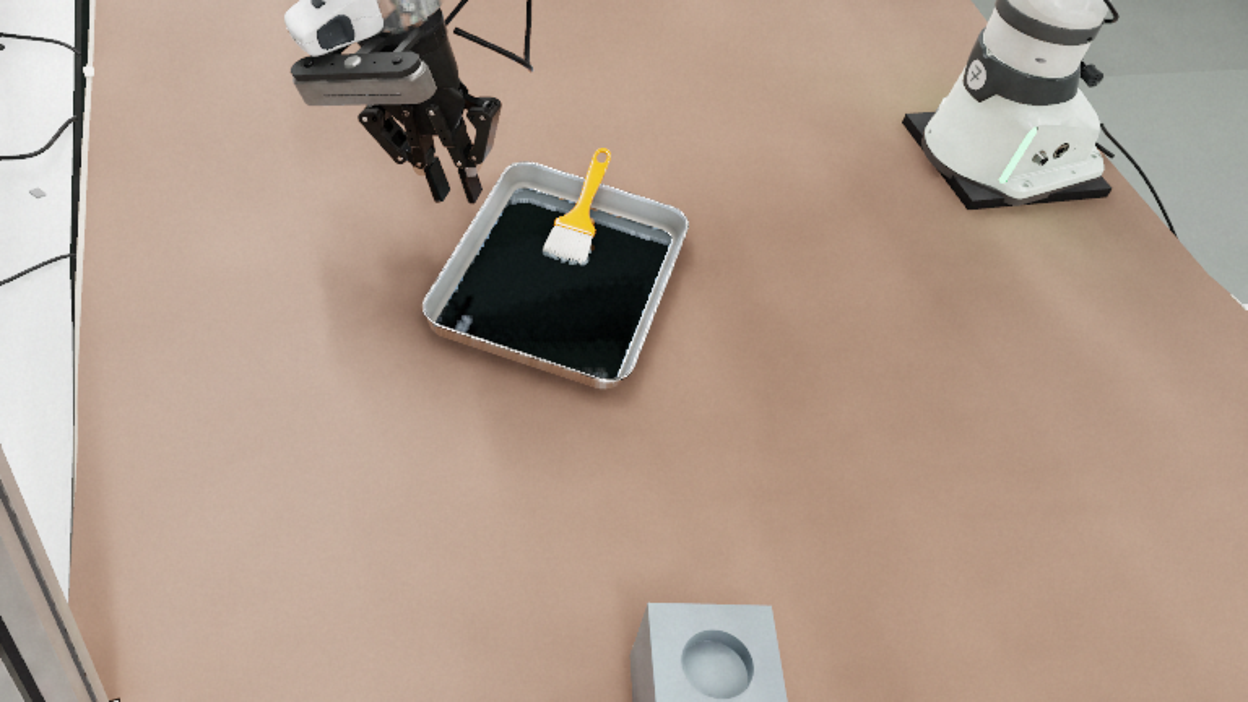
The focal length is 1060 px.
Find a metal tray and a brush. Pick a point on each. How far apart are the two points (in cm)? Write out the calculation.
Metal tray: at (546, 314), depth ≈ 102.7 cm
Brush: at (576, 234), depth ≈ 109.6 cm
Gap in the image plane ≈ 8.8 cm
Depth gap = 109.6 − 102.7 = 6.9 cm
Distance = √(gap in the image plane² + depth gap²) = √(8.8² + 6.9²) = 11.2 cm
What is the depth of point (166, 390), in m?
0.90
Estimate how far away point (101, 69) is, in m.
1.18
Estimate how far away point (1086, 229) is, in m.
1.26
